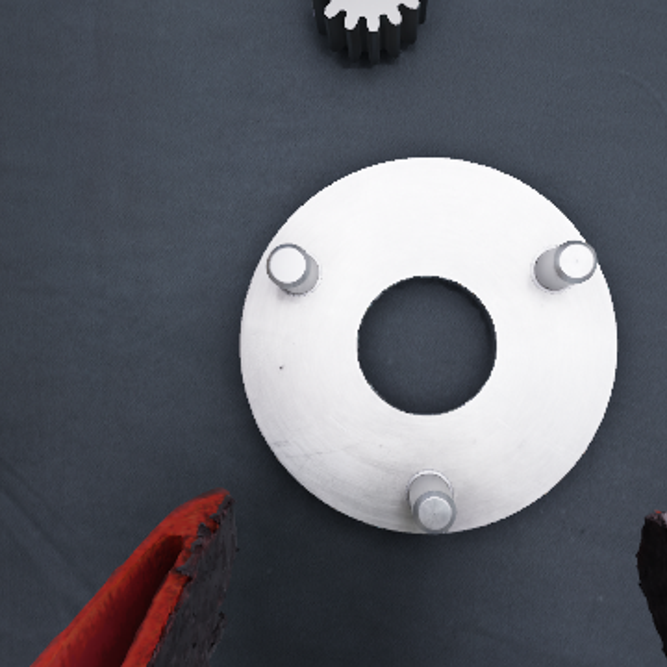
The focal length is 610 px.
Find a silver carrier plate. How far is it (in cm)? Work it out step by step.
Pixel: (299, 310)
Opposite edges: (239, 345), (616, 345)
Size in pixels = 616 - 239 = 377 px
Real size ≈ 13.7 cm
Depth = focal length * real size / size in pixels = 610 * 13.7 / 377 = 22.2 cm
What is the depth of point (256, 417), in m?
0.224
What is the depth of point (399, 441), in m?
0.223
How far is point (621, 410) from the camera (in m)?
0.228
